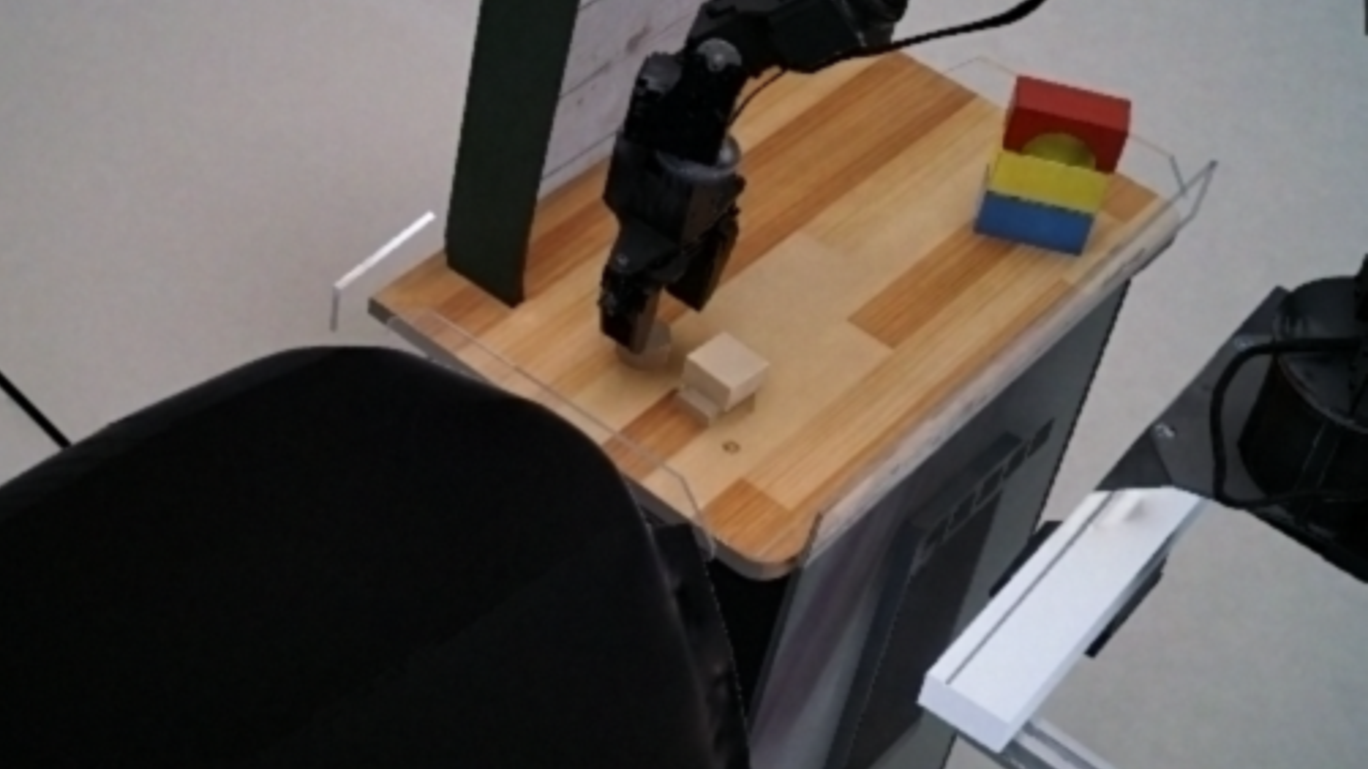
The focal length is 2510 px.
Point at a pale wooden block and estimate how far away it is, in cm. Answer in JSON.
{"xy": [715, 372], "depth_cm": 121.0}
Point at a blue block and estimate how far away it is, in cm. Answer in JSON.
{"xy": [1066, 235], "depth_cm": 134.6}
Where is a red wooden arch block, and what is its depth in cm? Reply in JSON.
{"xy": [1080, 113], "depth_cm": 130.1}
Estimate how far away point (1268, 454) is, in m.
1.144
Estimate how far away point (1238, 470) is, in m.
1.158
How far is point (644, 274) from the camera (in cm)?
116.6
